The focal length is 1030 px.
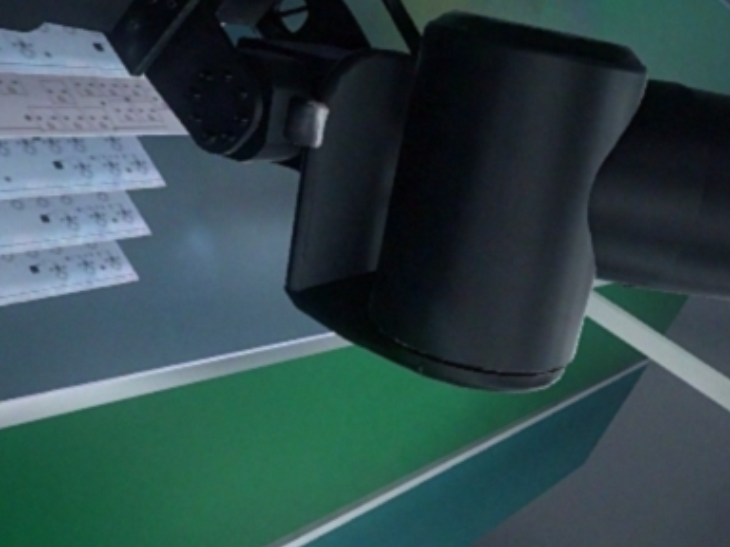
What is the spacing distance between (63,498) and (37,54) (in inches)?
25.55

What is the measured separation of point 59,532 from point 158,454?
141 millimetres

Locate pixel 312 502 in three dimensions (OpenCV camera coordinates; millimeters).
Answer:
(-88, 386, 1712)

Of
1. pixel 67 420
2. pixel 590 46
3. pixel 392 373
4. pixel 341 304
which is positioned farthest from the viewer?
pixel 392 373

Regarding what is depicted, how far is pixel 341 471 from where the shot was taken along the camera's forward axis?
174.0 centimetres

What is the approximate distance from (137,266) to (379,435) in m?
0.927

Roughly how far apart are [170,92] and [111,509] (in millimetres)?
899

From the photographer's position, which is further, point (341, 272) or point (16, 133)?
point (16, 133)

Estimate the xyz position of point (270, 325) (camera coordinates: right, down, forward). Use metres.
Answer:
(-0.110, 0.062, 1.211)

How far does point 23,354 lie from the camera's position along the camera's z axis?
2.899 ft

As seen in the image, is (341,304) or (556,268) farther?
(341,304)

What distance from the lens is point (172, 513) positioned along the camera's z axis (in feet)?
4.295

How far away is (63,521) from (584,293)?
891mm

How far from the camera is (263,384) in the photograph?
4.300 feet

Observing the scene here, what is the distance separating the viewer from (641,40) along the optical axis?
168.1cm

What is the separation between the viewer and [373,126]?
15.31 inches

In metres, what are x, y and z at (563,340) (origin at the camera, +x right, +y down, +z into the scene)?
(0.069, 0.024, 0.356)

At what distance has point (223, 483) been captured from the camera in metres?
1.382

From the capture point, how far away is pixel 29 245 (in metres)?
0.617

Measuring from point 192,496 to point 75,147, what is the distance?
0.779 metres

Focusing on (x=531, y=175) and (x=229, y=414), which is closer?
(x=531, y=175)

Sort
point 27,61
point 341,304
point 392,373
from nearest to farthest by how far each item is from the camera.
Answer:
1. point 341,304
2. point 27,61
3. point 392,373

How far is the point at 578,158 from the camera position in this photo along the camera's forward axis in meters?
0.331
